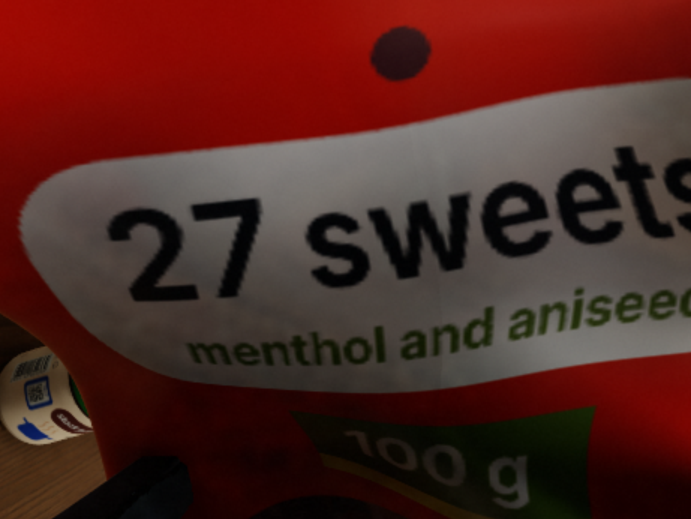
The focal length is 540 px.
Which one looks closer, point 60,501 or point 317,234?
point 317,234

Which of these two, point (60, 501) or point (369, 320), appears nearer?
point (369, 320)

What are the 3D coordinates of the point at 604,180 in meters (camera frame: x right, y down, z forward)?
(0.028, -0.008, 0.055)

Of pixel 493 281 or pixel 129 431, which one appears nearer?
pixel 493 281

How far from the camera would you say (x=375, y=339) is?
0.055m

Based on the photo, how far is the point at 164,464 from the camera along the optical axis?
0.079 m

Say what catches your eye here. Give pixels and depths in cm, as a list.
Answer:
- jar [42, 402]: 36.0 cm

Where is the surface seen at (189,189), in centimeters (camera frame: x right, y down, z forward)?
(-1.5, -0.7, 5.5)

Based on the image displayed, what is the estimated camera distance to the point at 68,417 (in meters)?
0.361

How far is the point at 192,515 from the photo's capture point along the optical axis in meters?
0.085

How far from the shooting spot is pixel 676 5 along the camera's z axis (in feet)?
0.180

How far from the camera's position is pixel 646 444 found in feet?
0.180

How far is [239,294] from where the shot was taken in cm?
5.7

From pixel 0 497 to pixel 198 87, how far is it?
15.79 inches

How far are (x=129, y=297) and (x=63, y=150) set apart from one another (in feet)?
0.052

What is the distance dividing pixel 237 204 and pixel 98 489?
45 millimetres

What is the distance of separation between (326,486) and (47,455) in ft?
1.296

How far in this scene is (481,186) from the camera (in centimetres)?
5.5
